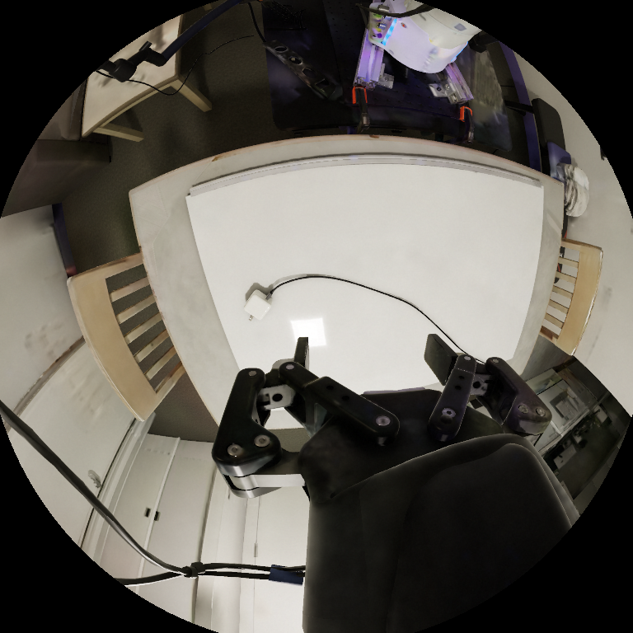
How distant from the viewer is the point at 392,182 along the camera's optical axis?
0.360 metres

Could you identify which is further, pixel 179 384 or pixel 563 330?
pixel 179 384

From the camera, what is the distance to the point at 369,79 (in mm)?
248

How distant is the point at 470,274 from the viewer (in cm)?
45.4

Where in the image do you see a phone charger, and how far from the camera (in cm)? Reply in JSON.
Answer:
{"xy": [257, 305], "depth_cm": 43.6}

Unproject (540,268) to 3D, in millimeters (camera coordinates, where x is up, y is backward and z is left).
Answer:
(149, -452, -694)

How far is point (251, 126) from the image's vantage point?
833 mm

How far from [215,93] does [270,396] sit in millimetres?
1451

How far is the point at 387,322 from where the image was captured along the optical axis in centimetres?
50.3

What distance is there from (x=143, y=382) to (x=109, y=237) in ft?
4.066

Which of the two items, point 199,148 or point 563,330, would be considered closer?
point 563,330

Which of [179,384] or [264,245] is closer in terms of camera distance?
[264,245]

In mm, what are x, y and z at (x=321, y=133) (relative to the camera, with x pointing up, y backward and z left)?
(904, -878, -22)

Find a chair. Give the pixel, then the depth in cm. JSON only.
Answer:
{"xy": [101, 321], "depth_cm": 37.3}

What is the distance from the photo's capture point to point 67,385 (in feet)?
2.743

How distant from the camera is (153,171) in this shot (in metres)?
0.872

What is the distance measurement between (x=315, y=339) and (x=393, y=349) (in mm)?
198

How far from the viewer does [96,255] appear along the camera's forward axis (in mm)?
1036

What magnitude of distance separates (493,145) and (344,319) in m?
0.593
